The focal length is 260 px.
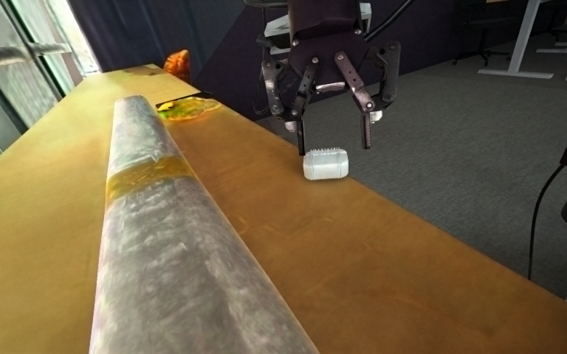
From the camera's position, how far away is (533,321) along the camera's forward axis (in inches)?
5.45

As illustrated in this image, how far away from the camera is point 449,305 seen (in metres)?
0.152

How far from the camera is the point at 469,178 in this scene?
136.7cm

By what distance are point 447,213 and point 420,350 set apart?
1.243m

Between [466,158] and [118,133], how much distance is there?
5.848 feet

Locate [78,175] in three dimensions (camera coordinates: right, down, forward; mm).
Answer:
(-307, -2, 386)

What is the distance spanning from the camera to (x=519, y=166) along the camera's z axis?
4.589ft

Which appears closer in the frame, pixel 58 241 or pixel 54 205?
pixel 58 241

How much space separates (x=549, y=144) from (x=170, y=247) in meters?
2.186

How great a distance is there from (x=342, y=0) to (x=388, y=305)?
0.839ft

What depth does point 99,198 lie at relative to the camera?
0.318m

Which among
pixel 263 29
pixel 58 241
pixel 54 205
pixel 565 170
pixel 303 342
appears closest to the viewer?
pixel 303 342

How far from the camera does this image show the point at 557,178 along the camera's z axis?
50.04 inches

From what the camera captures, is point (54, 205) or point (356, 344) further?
point (54, 205)

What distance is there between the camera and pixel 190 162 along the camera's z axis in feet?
1.216

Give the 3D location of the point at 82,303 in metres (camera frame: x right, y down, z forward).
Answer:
(-0.148, 0.093, 0.189)

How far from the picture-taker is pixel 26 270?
22.8cm

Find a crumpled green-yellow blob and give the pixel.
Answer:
(193, 110)
